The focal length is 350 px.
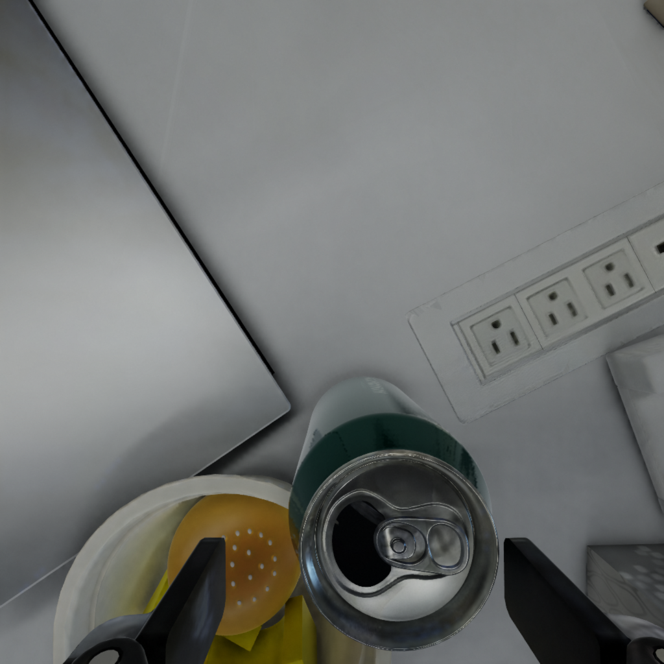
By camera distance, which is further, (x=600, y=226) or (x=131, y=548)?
(x=600, y=226)

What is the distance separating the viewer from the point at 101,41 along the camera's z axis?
8.59 inches

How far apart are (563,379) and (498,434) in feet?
0.170

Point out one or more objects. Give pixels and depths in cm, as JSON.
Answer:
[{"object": "green can", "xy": [390, 513], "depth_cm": 9.7}]

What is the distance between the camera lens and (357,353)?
216mm

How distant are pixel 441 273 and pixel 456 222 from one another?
3.3 cm

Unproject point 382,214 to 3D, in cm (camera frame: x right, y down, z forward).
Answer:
(3.1, -7.3, 21.5)

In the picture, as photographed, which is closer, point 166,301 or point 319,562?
point 319,562

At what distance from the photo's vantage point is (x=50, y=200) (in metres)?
0.190

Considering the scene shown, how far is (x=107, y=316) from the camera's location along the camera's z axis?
0.188 m

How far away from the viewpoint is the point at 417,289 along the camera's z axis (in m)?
0.215

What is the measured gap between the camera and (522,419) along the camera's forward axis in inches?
8.43

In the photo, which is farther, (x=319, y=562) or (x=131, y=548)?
(x=131, y=548)

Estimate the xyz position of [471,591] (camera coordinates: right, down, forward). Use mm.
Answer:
(38, 71, 96)

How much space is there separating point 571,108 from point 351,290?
17.5 centimetres

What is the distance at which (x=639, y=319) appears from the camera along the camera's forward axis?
8.36 inches

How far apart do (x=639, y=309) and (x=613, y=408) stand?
6.2 centimetres

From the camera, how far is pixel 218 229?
21.7 centimetres
